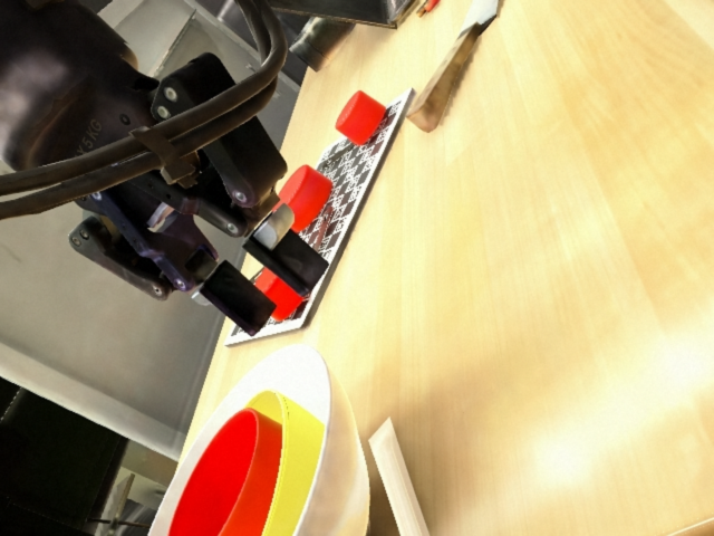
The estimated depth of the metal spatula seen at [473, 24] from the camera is 62 centimetres.
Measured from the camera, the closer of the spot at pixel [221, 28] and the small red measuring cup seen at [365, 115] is the small red measuring cup seen at [365, 115].
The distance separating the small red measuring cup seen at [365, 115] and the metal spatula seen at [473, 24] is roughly 14 centimetres.
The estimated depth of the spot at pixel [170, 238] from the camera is 30 centimetres.
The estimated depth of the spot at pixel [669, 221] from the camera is 28 centimetres.
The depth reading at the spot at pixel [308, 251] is 29 centimetres.
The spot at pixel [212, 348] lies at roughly 97 centimetres from the camera.
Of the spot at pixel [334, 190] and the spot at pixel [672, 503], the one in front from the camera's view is the spot at pixel [672, 503].
